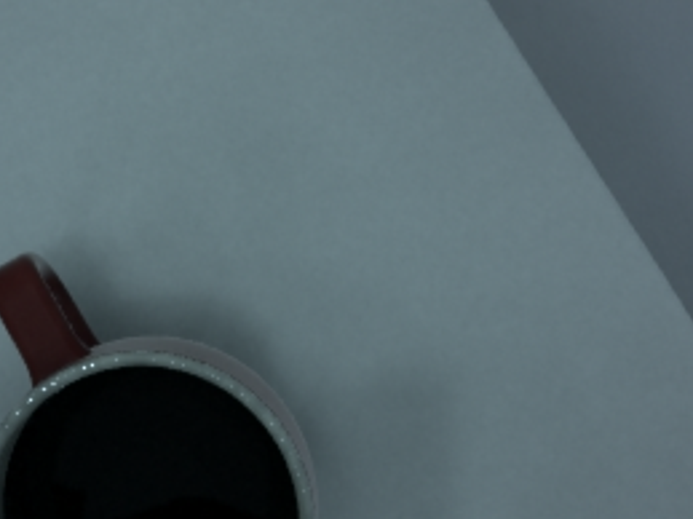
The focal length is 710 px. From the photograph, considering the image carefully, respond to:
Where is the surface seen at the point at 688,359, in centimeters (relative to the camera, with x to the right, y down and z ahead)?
(11.4, 3.6, 27.6)

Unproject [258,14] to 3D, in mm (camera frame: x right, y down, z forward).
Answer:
(-35, -91, 270)

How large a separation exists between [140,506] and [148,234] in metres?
0.099

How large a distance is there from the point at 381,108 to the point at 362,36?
0.095 feet

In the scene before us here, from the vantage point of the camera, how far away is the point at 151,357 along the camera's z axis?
15.4 centimetres

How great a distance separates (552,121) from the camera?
284 mm

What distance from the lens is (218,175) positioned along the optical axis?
255mm

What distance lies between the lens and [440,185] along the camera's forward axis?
271mm

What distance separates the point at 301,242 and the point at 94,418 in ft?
0.329

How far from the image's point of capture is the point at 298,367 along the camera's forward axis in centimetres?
24.8

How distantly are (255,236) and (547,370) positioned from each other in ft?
0.364

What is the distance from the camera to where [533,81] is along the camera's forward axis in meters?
0.286

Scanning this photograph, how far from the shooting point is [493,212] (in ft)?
0.895

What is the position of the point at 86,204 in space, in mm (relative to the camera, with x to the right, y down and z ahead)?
(-93, -20, 243)

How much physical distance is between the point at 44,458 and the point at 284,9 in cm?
18.3

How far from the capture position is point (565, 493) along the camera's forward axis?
0.848 ft

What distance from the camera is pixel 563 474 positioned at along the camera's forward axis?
259mm
